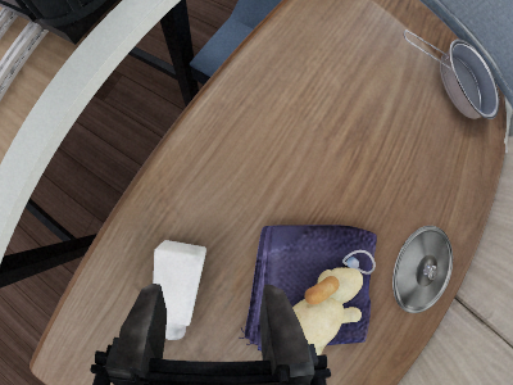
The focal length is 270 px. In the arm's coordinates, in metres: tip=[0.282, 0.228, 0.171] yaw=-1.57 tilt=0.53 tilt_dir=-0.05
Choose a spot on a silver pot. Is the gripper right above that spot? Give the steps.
Silver pot: at (470, 93)
Spot straight below the gripper: (213, 264)
Offset right in the picture ≈ 0.318 m
Offset up in the picture ≈ 0.185 m
Picture right, in the arm's axes = (cos(yaw), sin(yaw)) = (cos(-1.57), sin(-1.57)) = (0.001, -1.000)
Picture up, in the arm's axes = (-sin(yaw), cos(yaw)) = (1.000, 0.001)
Move = offset right · picture right + offset up · picture up = 0.318 · (0.001, -1.000) + 0.185 · (1.000, 0.001) = (0.185, -0.318) m
Goal = tip + move = (0.282, 0.228) + (0.185, -0.318) = (0.467, -0.090) m
Distance to move = √(0.185² + (-0.318)²) = 0.368 m
Lined up (within 0.02 m)? 0.368 ≥ 0.02, so no
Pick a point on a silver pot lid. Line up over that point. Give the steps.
Silver pot lid: at (421, 279)
Spot straight below the gripper: (213, 264)
Offset right in the picture ≈ 0.203 m
Offset up in the picture ≈ -0.028 m
Picture right, in the arm's axes = (cos(yaw), sin(yaw)) = (cos(-1.57), sin(-1.57)) = (0.001, -1.000)
Picture up, in the arm's axes = (-sin(yaw), cos(yaw)) = (1.000, 0.001)
Move = offset right · picture right + offset up · picture up = 0.203 · (0.001, -1.000) + (-0.028) · (1.000, 0.001) = (-0.028, -0.203) m
Goal = tip + move = (0.282, 0.228) + (-0.028, -0.203) = (0.254, 0.025) m
Distance to move = √((-0.028)² + (-0.203)²) = 0.205 m
Lined up before the move (within 0.02 m)? 0.205 ≥ 0.02, so no
